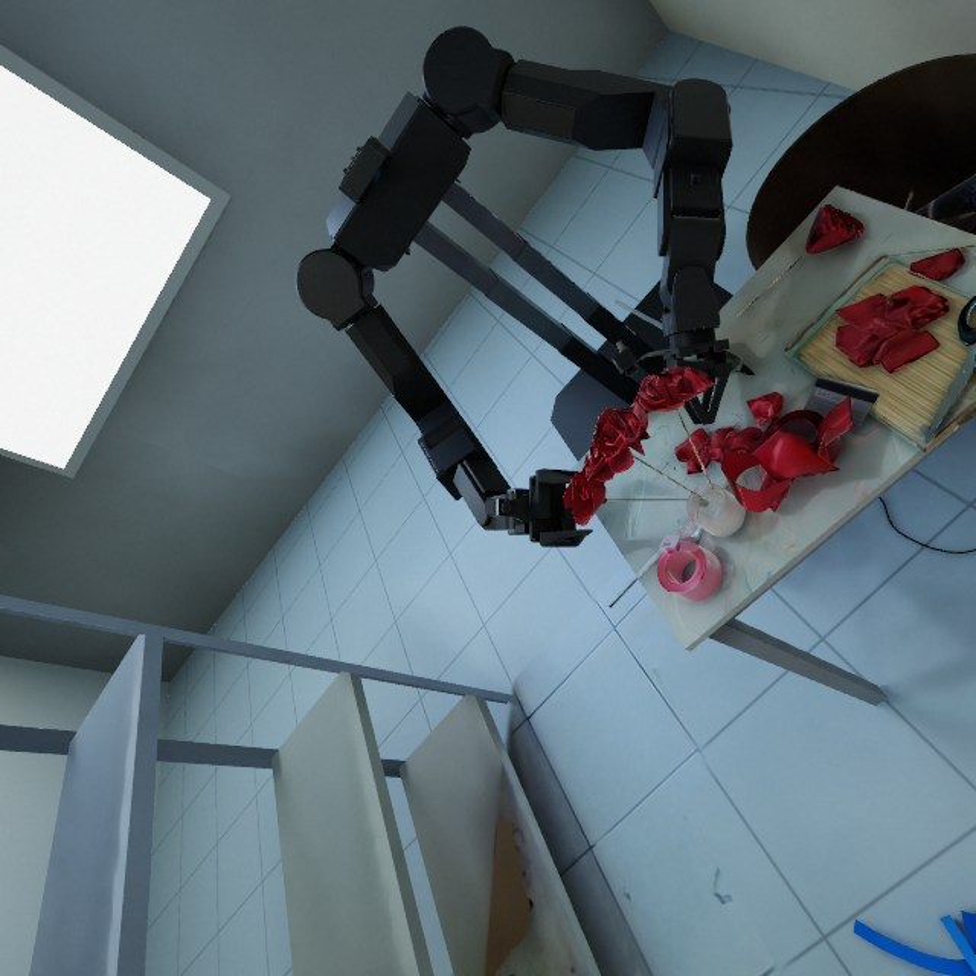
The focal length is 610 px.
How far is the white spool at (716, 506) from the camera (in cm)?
79.0
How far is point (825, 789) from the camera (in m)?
1.265
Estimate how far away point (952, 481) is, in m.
1.296
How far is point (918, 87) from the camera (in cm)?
131.1
